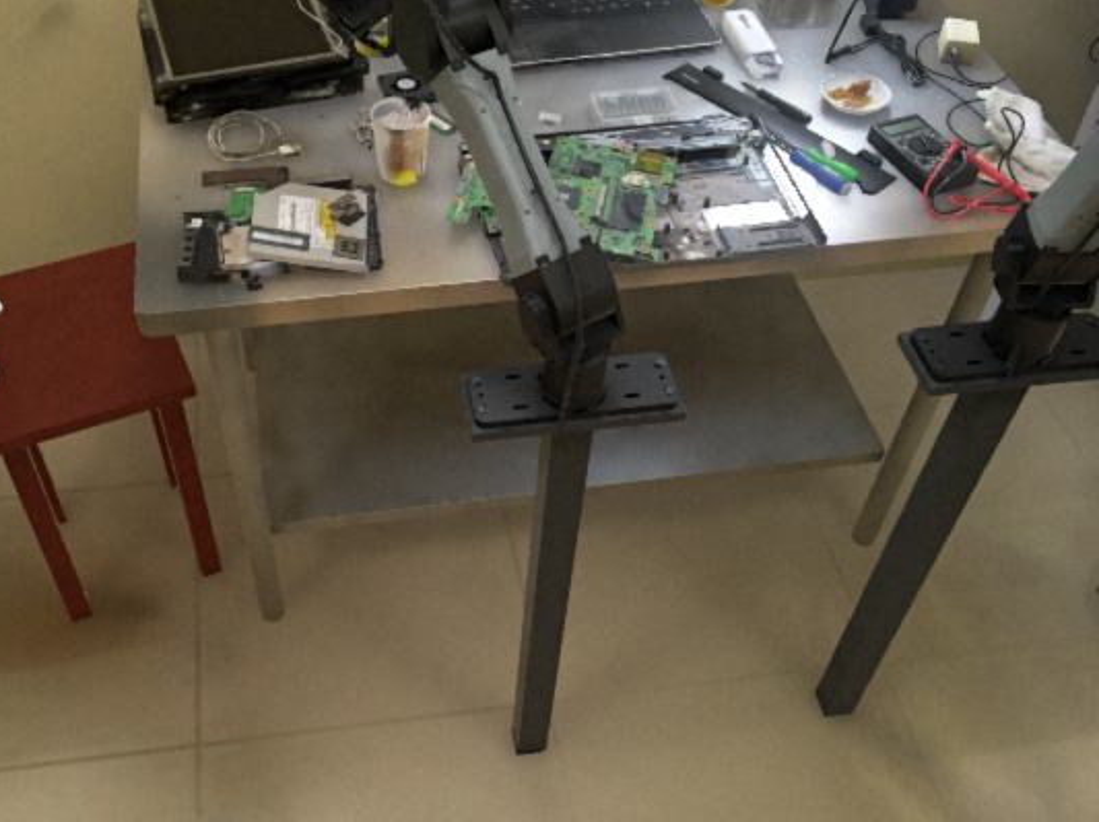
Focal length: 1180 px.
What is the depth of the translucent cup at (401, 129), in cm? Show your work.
Physical size ~ 10.3 cm
Edge pixels: (401, 95), (401, 185)
Apparent size = 185 - 95 = 90 px
Depth = focal length * physical size / apparent size = 1180 * 10.3 / 90 = 135.0 cm
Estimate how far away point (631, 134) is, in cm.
141.4
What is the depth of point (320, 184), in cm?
135.2
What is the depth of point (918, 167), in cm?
137.6
